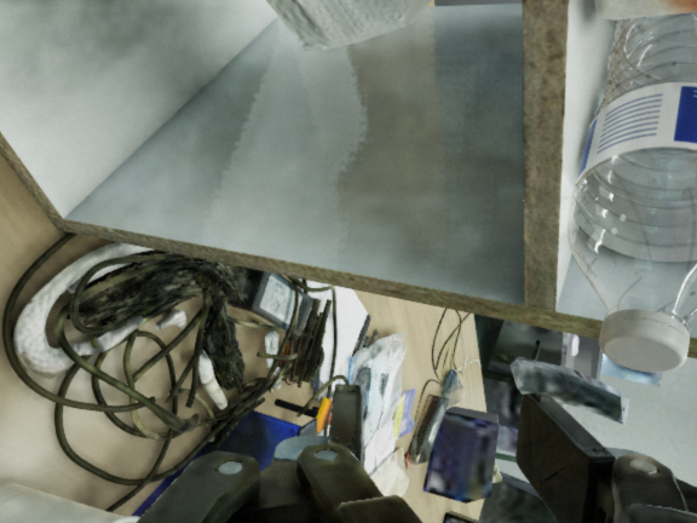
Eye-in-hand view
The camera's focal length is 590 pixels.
1. Camera-to-spot at pixel (73, 413) range?
~16.7 in
2. Is the clear water bottle near (647, 214) or the tangled black cables near (148, 292) the nearer one?
the clear water bottle
3. The spot at pixel (558, 91) to the dark blue case near (456, 457), how far?
~48.7 in
4. Determine whether the dark blue case near (456, 457) is positioned at a distance of less than 37 in from the camera.
nope
5. Please compute the straight-line distance between the tangled black cables near (148, 292) and the clear water bottle near (647, 214).
~14.0 in
6. What's the z-distance of the spot at pixel (468, 351) from the camera?
~59.1 in
7. What depth would a depth sensor at the camera report for the spot at pixel (558, 91)?
~6.9 in
8. Need to know the nearer one: the spot at pixel (330, 76) or the spot at pixel (101, 32).
the spot at pixel (101, 32)
